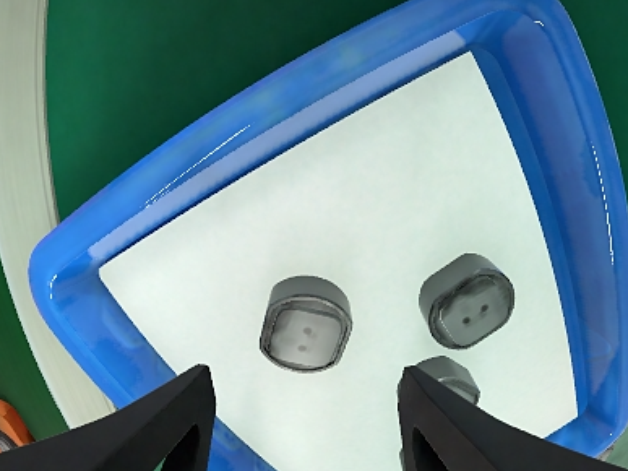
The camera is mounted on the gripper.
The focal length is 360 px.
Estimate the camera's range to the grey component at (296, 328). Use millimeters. Looks like 98 mm.
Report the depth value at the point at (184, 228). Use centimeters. Around 10.3 cm.
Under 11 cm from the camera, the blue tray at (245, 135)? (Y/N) Y.
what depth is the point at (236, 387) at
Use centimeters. That's 12.4 cm.
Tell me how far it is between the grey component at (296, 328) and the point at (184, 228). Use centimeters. About 4.3 cm.
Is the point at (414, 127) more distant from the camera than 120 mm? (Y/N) N.
